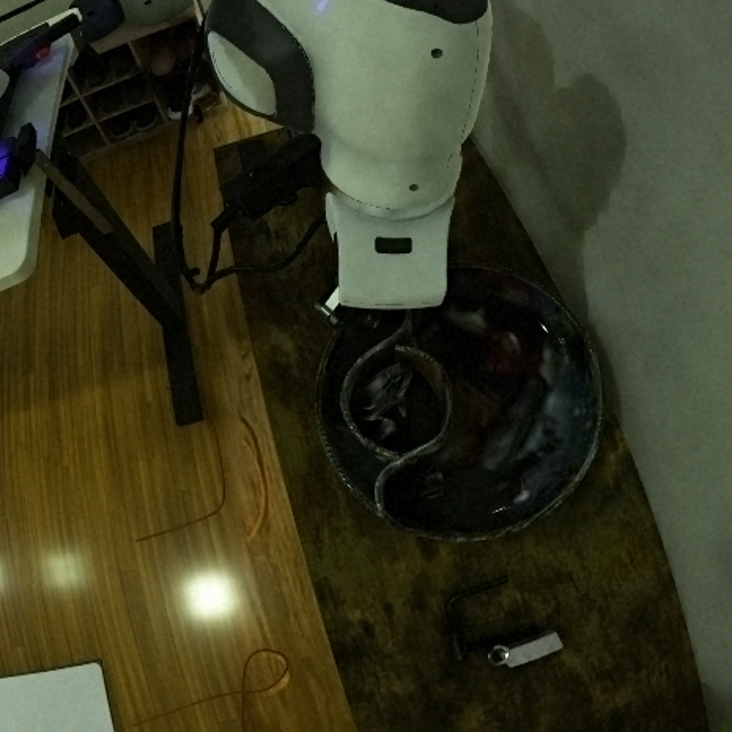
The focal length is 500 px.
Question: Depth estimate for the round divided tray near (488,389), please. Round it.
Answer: 50 cm

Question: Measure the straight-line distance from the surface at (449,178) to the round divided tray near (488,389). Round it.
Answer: 27 cm

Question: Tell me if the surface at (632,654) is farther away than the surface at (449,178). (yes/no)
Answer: yes

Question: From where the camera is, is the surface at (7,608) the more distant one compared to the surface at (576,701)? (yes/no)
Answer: yes

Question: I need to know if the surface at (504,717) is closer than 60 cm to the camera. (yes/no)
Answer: yes

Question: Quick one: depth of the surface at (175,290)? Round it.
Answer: 135 cm

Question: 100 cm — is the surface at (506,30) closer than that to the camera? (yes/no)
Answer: yes

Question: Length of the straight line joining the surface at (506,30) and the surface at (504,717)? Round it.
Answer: 69 cm

